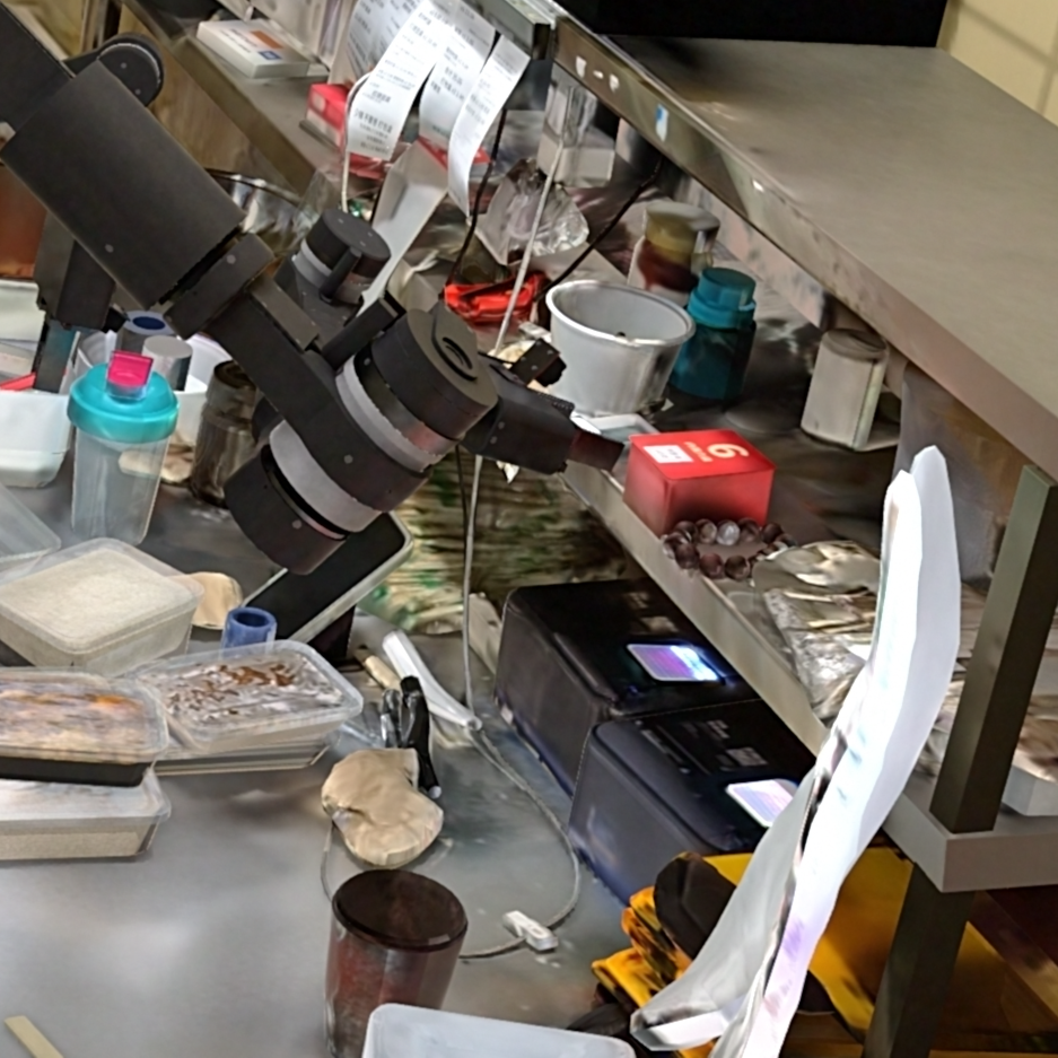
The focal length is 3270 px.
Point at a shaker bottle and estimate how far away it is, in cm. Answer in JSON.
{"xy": [134, 413], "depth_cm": 273.1}
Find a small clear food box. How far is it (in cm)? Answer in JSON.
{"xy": [72, 768], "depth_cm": 233.2}
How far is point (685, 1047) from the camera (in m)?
2.050
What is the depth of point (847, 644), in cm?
211.9
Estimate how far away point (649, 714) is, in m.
2.515
